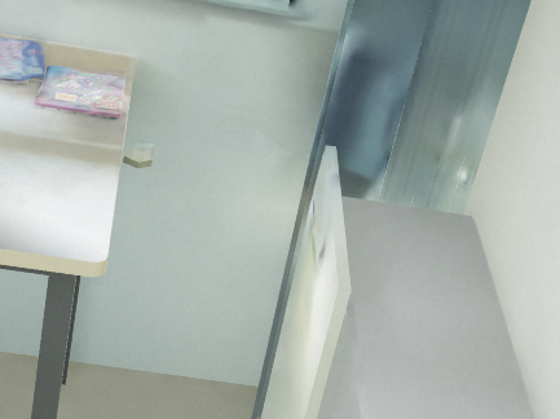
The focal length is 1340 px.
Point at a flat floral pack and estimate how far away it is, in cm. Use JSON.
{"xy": [76, 87], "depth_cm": 236.1}
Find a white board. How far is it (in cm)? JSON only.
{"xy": [327, 250], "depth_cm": 226.7}
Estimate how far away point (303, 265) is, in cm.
250.7
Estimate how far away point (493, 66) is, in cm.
252.0
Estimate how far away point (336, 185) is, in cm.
234.8
